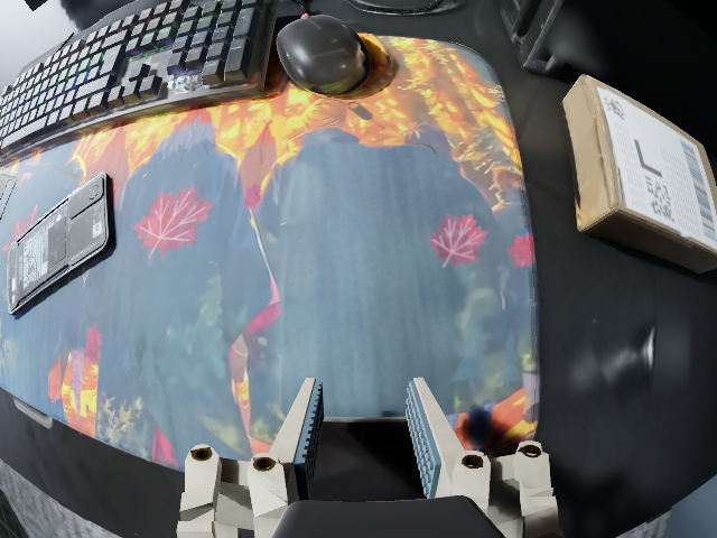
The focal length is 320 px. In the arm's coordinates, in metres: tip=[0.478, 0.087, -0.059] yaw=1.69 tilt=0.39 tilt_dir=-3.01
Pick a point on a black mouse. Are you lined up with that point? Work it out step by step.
Black mouse: pixel (318, 68)
Going straight down, the gripper lands at: (364, 390)
Gap right in the image ≈ -0.030 m
Gap up in the image ≈ 0.206 m
Image right, in the arm's axes = (cos(yaw), sin(yaw)) = (cos(1.69), sin(1.69)) = (-0.119, 0.993)
Image up, in the arm's axes = (-sin(yaw), cos(yaw)) = (-0.993, -0.119)
Move = gap right × image right + gap up × image up = -0.030 × (-0.119, 0.993) + 0.206 × (-0.993, -0.119) = (-0.201, -0.054) m
Target = tip + move = (0.478, 0.087) + (-0.201, -0.054) = (0.277, 0.033) m
Distance to move = √((-0.201)² + (-0.054)²) = 0.208 m
Lined up (within 0.02 m)? 0.208 ≥ 0.02, so no
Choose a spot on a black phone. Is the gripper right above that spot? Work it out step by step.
Black phone: pixel (26, 258)
Going straight down, the gripper lands at: (364, 390)
Gap right in the image ≈ -0.302 m
Gap up in the image ≈ 0.077 m
Image right, in the arm's axes = (cos(yaw), sin(yaw)) = (cos(1.69), sin(1.69)) = (-0.119, 0.993)
Image up, in the arm's axes = (-sin(yaw), cos(yaw)) = (-0.993, -0.119)
Move = gap right × image right + gap up × image up = -0.302 × (-0.119, 0.993) + 0.077 × (-0.993, -0.119) = (-0.041, -0.309) m
Target = tip + move = (0.478, 0.087) + (-0.041, -0.309) = (0.437, -0.222) m
Distance to move = √((-0.041)² + (-0.309)²) = 0.312 m
Lined up (within 0.02 m)? 0.312 ≥ 0.02, so no
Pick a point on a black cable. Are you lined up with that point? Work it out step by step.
Black cable: pixel (393, 10)
Going straight down, the gripper lands at: (364, 390)
Gap right in the image ≈ 0.033 m
Gap up in the image ≈ 0.326 m
Image right, in the arm's axes = (cos(yaw), sin(yaw)) = (cos(1.69), sin(1.69)) = (-0.119, 0.993)
Image up, in the arm's axes = (-sin(yaw), cos(yaw)) = (-0.993, -0.119)
Move = gap right × image right + gap up × image up = 0.033 × (-0.119, 0.993) + 0.326 × (-0.993, -0.119) = (-0.328, -0.006) m
Target = tip + move = (0.478, 0.087) + (-0.328, -0.006) = (0.150, 0.081) m
Distance to move = √((-0.328)² + (-0.006)²) = 0.328 m
Lined up (within 0.02 m)? 0.328 ≥ 0.02, so no
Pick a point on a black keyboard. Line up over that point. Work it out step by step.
Black keyboard: pixel (186, 36)
Going straight down, the gripper lands at: (364, 390)
Gap right in the image ≈ -0.145 m
Gap up in the image ≈ 0.259 m
Image right, in the arm's axes = (cos(yaw), sin(yaw)) = (cos(1.69), sin(1.69)) = (-0.119, 0.993)
Image up, in the arm's axes = (-sin(yaw), cos(yaw)) = (-0.993, -0.119)
Move = gap right × image right + gap up × image up = -0.145 × (-0.119, 0.993) + 0.259 × (-0.993, -0.119) = (-0.240, -0.175) m
Target = tip + move = (0.478, 0.087) + (-0.240, -0.175) = (0.238, -0.088) m
Distance to move = √((-0.240)² + (-0.175)²) = 0.297 m
Lined up already (within 0.02 m)? 0.297 ≥ 0.02, so no
